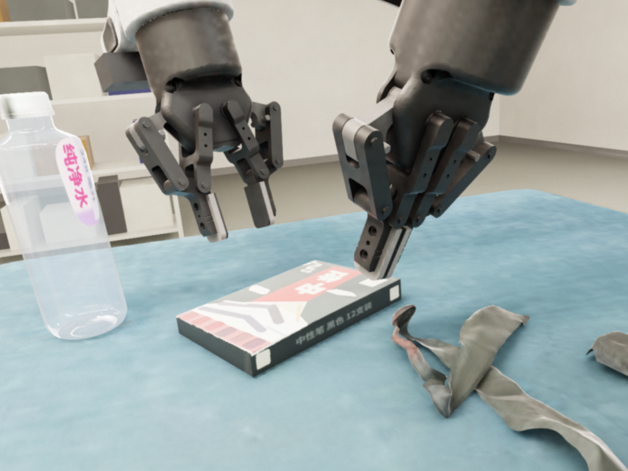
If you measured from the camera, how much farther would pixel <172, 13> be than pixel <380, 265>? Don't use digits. Seventy-nine millimetres
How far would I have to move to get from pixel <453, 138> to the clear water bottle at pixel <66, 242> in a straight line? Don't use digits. Two hundred sixty-seven millimetres
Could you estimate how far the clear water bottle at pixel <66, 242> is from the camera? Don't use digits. Three hundred seventy-eight millimetres
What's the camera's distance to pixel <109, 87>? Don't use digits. Four hundred sixty-four millimetres
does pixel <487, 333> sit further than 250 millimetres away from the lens Yes
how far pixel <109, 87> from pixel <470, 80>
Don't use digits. Three hundred twenty-five millimetres
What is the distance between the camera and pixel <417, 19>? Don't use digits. Two hundred sixty-one millimetres
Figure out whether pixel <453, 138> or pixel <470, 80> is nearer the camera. Pixel <470, 80>
